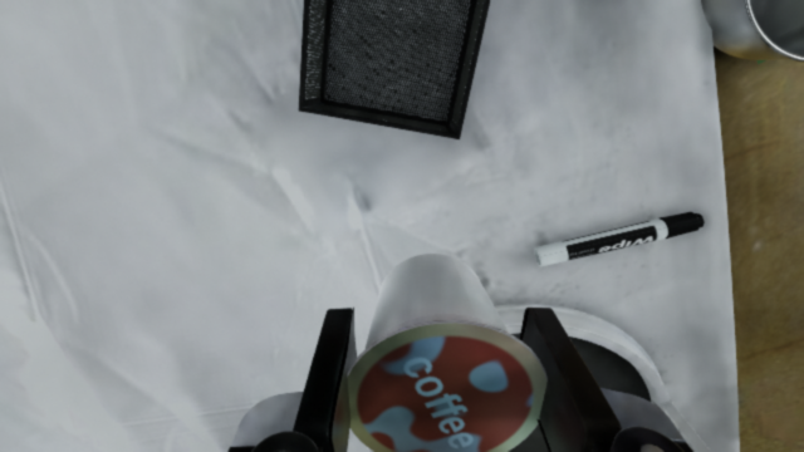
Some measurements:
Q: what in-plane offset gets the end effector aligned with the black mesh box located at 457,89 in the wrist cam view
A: Move 0.029 m right and 0.053 m up.
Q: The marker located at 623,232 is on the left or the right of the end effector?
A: It's right for the marker located at 623,232.
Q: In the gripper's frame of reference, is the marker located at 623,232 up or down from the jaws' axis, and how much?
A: The gripper should go 0.053 m down.
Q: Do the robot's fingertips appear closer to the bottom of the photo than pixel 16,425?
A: No.
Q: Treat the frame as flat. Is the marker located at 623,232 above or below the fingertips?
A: The marker located at 623,232 appears above the fingertips in the frame.
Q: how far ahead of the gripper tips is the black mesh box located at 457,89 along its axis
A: About 0.191 m, forward only.
